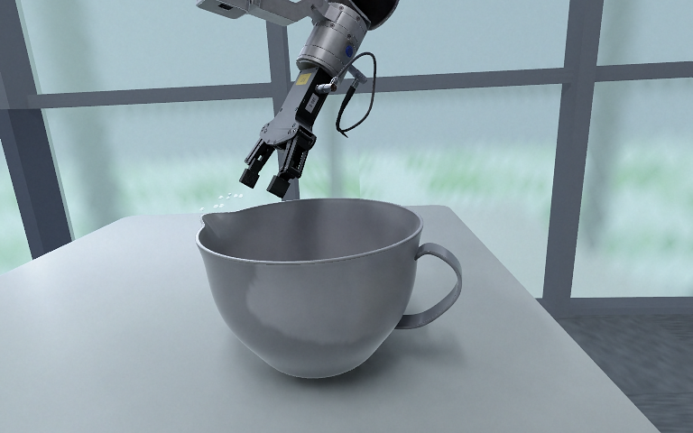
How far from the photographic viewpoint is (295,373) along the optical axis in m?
0.347

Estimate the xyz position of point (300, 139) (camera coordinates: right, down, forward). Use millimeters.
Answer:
(-47, -80, 413)

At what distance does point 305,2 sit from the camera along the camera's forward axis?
1.382 ft

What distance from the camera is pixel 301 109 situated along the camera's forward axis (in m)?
0.434

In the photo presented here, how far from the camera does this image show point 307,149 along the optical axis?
1.371 feet

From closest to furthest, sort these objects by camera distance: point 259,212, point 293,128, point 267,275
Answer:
point 267,275 < point 293,128 < point 259,212

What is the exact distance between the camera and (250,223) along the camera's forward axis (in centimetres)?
44.1

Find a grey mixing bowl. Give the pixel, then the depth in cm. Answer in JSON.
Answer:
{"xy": [341, 253], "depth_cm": 47.7}

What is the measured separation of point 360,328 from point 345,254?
0.561 ft

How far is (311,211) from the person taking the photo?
0.473 m

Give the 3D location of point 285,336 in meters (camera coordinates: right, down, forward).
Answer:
(-0.046, 0.091, 0.302)

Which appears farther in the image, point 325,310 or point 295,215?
point 295,215

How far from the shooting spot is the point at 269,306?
0.294 m

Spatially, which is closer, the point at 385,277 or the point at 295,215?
the point at 385,277

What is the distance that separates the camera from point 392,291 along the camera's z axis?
1.043ft

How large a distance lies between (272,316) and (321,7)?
1.088 feet

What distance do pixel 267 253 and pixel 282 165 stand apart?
0.111 meters

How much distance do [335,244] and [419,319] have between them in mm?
152
